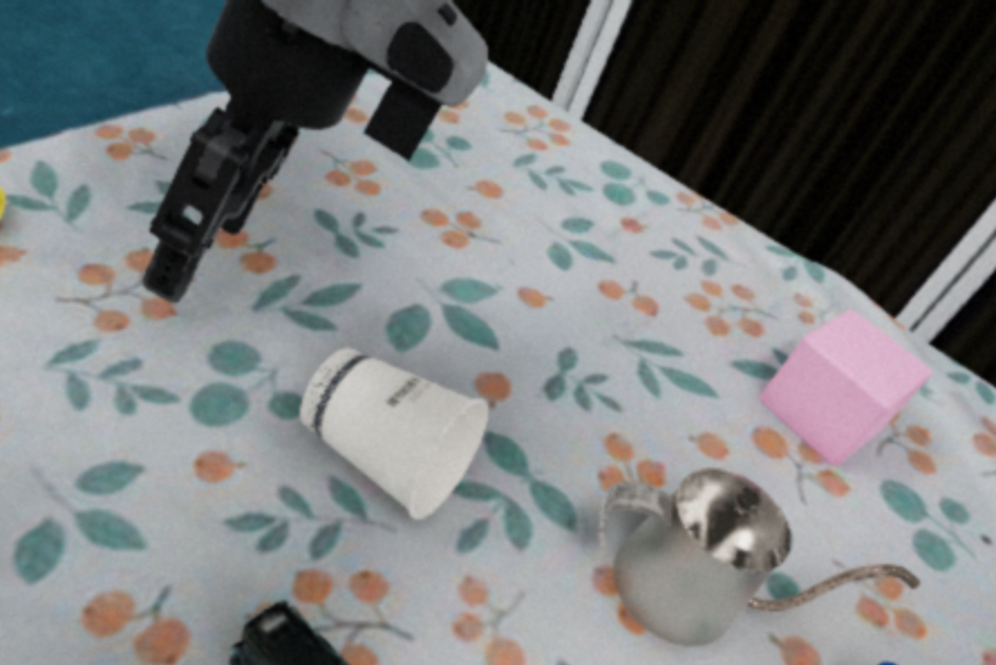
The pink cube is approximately 9.5 cm in width.
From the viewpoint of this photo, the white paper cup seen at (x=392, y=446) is 48.2 cm away.
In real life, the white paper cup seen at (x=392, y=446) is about 10.7 cm long.
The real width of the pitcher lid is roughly 6.4 cm.
